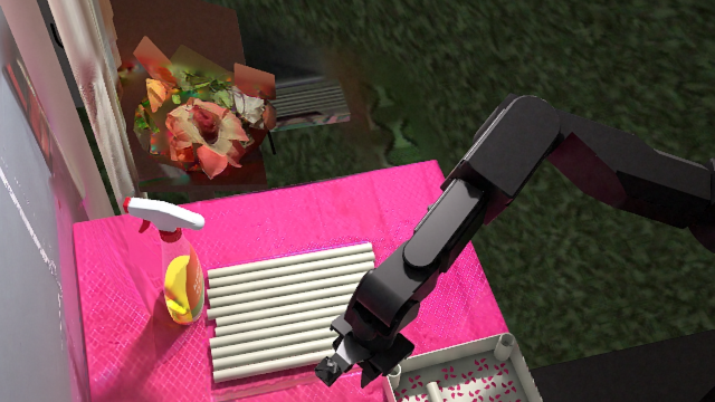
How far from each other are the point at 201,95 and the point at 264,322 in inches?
26.06

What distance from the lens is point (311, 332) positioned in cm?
127.9

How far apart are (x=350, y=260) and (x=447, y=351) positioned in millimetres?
235

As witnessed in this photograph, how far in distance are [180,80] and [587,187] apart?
907 millimetres

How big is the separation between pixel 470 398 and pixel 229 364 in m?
0.379

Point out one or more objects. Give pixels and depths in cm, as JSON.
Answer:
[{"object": "white plastic tube", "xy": [245, 371], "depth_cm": 123.6}, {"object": "spray bottle", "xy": [187, 300], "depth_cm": 123.1}, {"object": "white perforated tray", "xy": [507, 350], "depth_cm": 124.6}, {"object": "flower bouquet", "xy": [200, 107], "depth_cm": 161.8}]

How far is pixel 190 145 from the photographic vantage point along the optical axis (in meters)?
1.588

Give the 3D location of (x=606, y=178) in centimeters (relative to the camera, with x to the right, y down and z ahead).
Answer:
(35.7, -3.3, 114.6)

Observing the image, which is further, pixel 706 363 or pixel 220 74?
pixel 706 363

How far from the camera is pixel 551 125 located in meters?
1.101

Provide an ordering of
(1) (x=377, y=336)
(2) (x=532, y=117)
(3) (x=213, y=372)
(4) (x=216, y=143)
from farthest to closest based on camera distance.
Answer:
(4) (x=216, y=143), (3) (x=213, y=372), (2) (x=532, y=117), (1) (x=377, y=336)

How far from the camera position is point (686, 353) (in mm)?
1875

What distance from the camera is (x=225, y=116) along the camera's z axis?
1606 mm

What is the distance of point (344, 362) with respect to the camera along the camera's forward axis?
1.021 m

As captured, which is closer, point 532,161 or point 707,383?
point 532,161

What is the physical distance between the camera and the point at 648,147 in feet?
3.789

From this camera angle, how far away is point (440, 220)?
103.0 centimetres

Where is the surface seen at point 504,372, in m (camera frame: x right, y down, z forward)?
(0.233, 0.272, 1.267)
